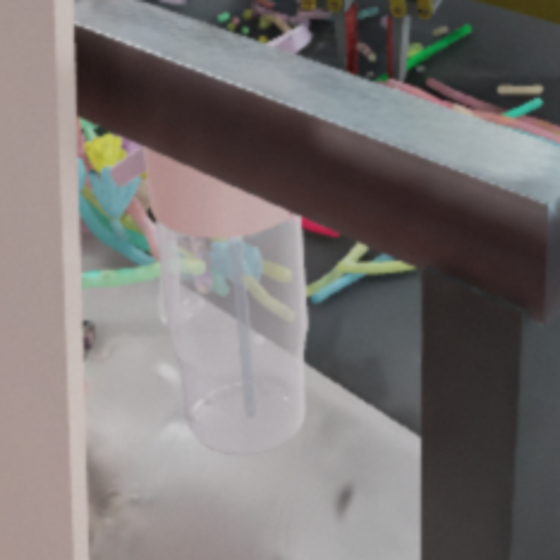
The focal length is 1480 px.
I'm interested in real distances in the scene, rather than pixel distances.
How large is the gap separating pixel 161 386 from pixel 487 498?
363mm

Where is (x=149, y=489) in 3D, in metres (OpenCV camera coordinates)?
(-0.064, 0.103, 0.731)

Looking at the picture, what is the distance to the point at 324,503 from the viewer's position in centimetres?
71.4

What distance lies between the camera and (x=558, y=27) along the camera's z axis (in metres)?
1.194

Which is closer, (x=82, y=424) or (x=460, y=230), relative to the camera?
(x=460, y=230)

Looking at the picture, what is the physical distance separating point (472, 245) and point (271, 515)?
31.6 centimetres

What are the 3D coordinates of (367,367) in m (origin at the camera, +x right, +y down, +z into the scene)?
(0.048, 0.048, 0.819)

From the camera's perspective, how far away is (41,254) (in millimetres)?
557

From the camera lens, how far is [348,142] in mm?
445

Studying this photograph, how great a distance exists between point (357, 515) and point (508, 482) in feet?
0.853

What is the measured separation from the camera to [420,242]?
17.34 inches

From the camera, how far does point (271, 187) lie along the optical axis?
18.99 inches

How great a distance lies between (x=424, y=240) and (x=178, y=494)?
1.065ft

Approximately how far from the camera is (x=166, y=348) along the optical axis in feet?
2.733

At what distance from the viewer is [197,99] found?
491 mm

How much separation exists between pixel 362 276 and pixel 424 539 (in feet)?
1.347

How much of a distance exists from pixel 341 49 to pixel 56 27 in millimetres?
614

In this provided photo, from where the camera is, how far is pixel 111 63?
52.0cm

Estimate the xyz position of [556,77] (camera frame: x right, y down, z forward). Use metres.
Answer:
(0.208, -0.152, 1.116)
